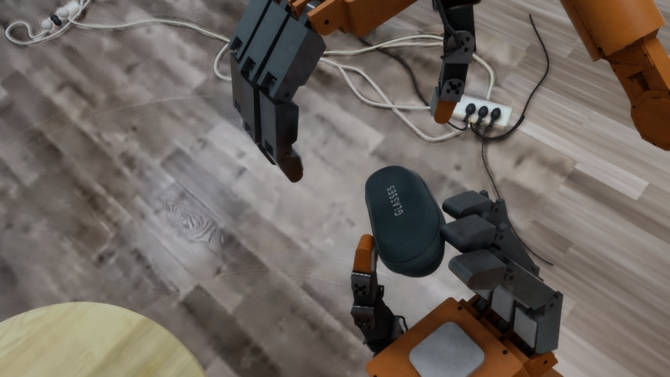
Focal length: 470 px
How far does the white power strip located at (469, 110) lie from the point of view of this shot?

~159.3 centimeters

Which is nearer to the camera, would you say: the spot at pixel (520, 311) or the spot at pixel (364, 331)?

the spot at pixel (520, 311)

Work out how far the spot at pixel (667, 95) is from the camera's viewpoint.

~47.9 centimeters

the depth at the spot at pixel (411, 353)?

~49.0 centimeters

